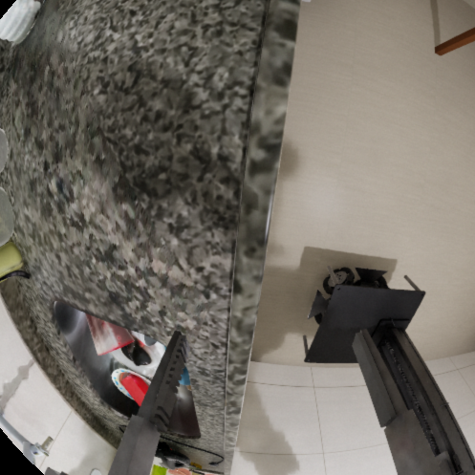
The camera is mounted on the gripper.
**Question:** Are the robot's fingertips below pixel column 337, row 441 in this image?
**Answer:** No.

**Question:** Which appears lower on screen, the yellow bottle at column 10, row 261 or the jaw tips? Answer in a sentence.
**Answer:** The jaw tips are lower in the 2D image.

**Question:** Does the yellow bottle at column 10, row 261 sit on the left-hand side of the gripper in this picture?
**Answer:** Yes.

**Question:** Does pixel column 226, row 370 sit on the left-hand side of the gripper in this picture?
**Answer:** Yes.

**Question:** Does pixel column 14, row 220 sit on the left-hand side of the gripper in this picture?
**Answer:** Yes.

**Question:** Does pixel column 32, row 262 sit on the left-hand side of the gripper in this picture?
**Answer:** Yes.

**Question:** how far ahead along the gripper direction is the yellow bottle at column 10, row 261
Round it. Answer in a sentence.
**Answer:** Looking down the gripper's axis, the fingertips are behind the yellow bottle at column 10, row 261 by 10 cm.

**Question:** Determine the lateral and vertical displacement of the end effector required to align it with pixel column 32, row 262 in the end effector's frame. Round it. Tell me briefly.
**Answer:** Move the gripper 40 cm left and 5 cm down.

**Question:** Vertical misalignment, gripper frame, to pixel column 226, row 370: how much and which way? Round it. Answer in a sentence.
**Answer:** On the wrist cam picture, pixel column 226, row 370 is away from where the fingers aim, vertically, by 19 cm down.

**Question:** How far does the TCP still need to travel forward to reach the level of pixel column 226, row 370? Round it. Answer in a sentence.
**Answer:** Along the gripper's pointing direction, pixel column 226, row 370 lies ahead of the fingertips by 10 cm.

